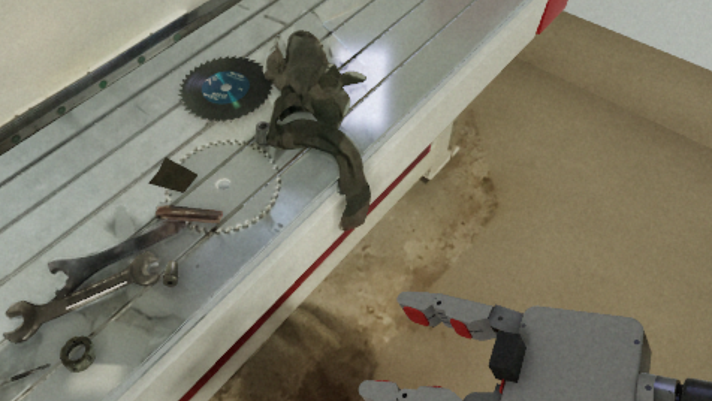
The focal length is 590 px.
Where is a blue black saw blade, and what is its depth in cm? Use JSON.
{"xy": [246, 89], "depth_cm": 115.2}
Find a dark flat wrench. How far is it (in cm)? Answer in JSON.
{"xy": [83, 271], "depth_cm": 89.3}
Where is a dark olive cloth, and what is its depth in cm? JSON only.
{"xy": [305, 71], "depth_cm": 110.8}
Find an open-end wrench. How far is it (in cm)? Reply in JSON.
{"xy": [33, 322], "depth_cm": 83.7}
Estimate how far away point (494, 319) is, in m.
0.648
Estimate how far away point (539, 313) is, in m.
0.625
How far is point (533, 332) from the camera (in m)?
0.611
